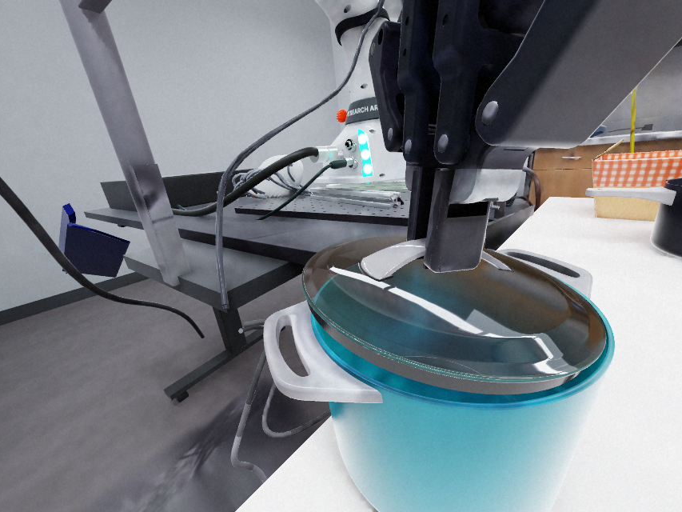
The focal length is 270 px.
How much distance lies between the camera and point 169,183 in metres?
0.777

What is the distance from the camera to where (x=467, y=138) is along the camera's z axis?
0.076m

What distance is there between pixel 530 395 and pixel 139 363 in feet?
5.926

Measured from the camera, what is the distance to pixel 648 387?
0.146 m

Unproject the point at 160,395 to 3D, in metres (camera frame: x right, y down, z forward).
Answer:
(-0.786, 0.613, 1.225)

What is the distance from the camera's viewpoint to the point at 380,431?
0.082 m

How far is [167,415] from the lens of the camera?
3.669 ft

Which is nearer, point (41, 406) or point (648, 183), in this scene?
point (648, 183)

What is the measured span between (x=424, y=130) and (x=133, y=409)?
1560 millimetres

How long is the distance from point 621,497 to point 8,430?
1889 mm

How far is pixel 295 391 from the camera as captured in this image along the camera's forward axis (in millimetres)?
77

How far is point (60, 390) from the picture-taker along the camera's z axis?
1.339m

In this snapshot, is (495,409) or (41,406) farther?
(41,406)

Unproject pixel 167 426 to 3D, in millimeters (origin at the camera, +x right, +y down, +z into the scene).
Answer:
(-661, 655, 1072)

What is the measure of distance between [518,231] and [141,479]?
1289 mm

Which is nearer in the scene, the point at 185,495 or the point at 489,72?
the point at 489,72

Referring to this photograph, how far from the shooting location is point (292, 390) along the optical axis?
0.252ft

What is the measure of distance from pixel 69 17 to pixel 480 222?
0.393 m

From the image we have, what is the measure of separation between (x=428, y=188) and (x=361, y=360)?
12.1 cm

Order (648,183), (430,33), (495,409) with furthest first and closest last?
(648,183), (430,33), (495,409)

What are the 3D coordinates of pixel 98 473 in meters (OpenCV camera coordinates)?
(-0.798, 0.721, 0.937)

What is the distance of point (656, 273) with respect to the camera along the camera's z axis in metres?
0.260

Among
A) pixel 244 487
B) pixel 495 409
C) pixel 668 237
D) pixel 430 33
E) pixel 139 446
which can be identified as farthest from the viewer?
pixel 139 446
